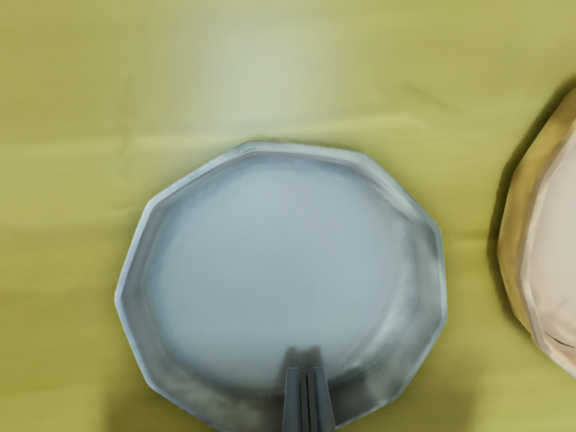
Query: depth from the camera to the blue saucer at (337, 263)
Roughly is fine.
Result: 5 inches.
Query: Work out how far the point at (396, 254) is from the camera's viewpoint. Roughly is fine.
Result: 5 inches.
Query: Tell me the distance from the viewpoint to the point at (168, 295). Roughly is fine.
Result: 5 inches.
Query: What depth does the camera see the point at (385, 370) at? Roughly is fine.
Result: 5 inches.
